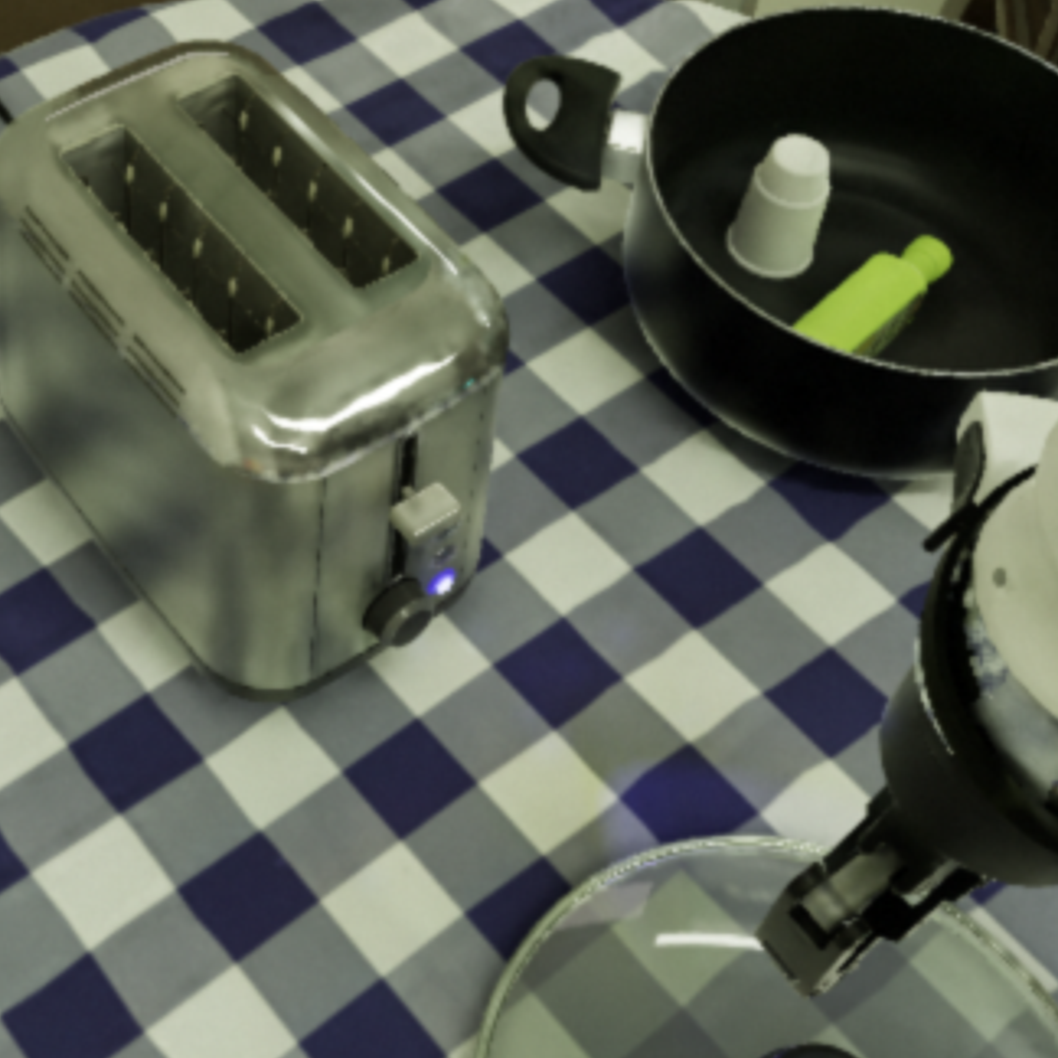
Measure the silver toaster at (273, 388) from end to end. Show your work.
Physical size ~ 28.0 cm
Endpoints: (44, 101), (448, 607)
Apparent size = sqrt((448 - 44)**2 + (607 - 101)**2) = 647 px
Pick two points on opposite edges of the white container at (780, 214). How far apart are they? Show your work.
Physical size ~ 7.7 cm
Endpoints: (761, 273), (806, 137)
Apparent size = sqrt((806 - 761)**2 + (273 - 137)**2) = 143 px
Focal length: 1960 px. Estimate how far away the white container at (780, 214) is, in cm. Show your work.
Depth = focal length * physical size / apparent size = 1960 * 7.7 / 143 = 105.5 cm
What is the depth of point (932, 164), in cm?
106.1
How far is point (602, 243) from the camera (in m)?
1.042
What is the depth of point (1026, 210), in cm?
103.2
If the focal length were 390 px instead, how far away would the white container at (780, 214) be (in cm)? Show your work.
Depth = focal length * physical size / apparent size = 390 * 7.7 / 143 = 21.0 cm
